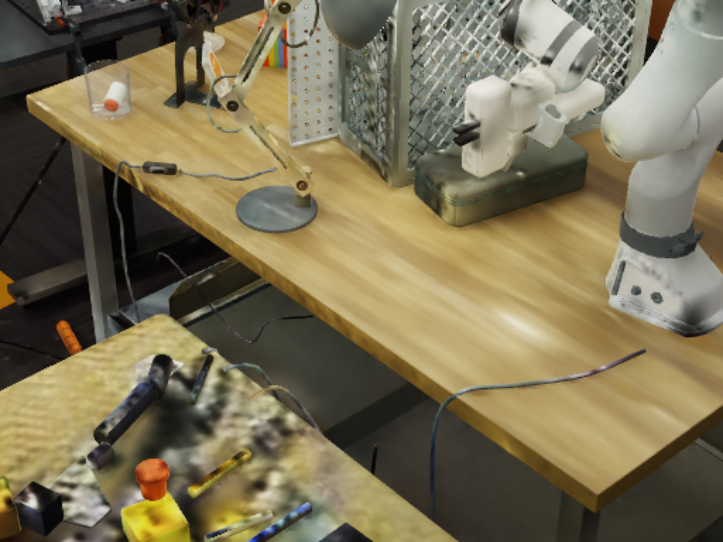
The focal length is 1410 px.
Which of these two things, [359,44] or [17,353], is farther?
[17,353]

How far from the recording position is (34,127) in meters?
4.30

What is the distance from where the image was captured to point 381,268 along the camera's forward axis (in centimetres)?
245.5

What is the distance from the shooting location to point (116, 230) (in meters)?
3.58

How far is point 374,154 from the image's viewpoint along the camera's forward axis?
8.791 feet

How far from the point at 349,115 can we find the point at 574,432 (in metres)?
0.90

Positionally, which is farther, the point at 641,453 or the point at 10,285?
the point at 10,285

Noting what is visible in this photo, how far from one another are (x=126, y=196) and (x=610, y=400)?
1725 mm

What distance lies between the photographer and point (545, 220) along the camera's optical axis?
2.58 meters

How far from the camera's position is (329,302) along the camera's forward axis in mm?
2374

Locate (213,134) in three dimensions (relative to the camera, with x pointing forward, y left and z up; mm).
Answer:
(2821, 294, 272)

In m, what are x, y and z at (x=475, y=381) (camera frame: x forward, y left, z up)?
(2.212, -0.178, -0.173)

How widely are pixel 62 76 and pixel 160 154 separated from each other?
1.94m

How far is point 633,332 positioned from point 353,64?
76.2cm

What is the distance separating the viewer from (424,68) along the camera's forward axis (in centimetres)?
254.5

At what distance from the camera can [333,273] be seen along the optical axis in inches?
96.19

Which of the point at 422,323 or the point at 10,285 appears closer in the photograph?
the point at 422,323
